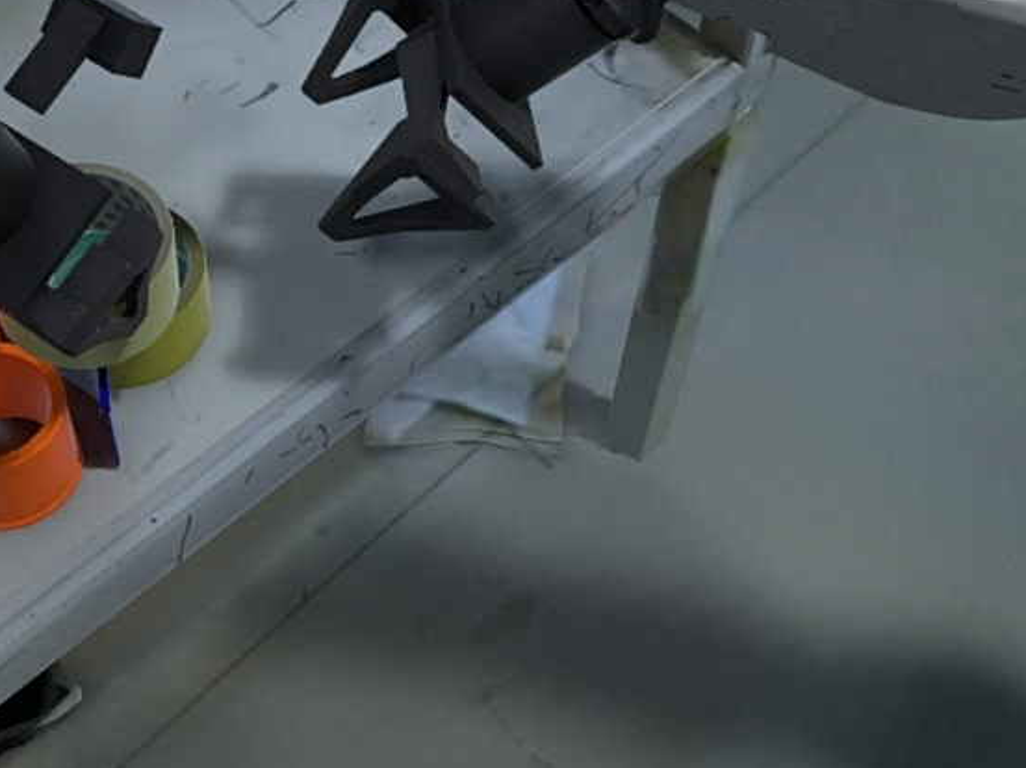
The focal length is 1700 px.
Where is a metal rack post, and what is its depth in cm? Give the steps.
Position in the image: (681, 303)
Edges: (651, 233), (721, 249)
Span in the image = √((721 − 651)² + (249 − 233)²) = 72 px
Actual span ≈ 5.0 cm
Depth = focal length × actual span ÷ span in the image = 1700 × 5.0 ÷ 72 = 118.1 cm
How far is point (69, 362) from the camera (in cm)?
80.1
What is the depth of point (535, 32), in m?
0.741
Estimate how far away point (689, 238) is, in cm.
116.0
